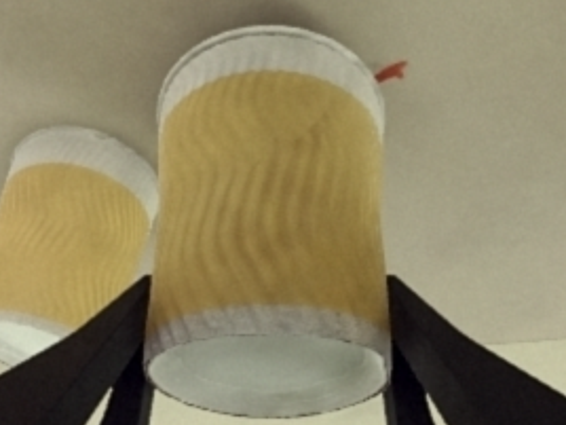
[request] what is the distance from camera to the surface at [157, 83] minus the distance to the surface at [231, 180]
1) 0.071 m
2) 0.125 m
3) 0.041 m
[reply] 1
[request] what is the distance from camera to the surface at [108, 239] minus the distance to the surface at [334, 185]
1) 0.108 m
2) 0.070 m
[reply] 2
[request] what is the distance from camera to the surface at [32, 347] minus the distance to the paper cup @ [231, 273]
1) 0.078 m
2) 0.044 m
[reply] 1
[request] From the camera, how far is the surface at [393, 132]?
1) 0.192 m
2) 0.353 m
3) 0.104 m
[reply] 1
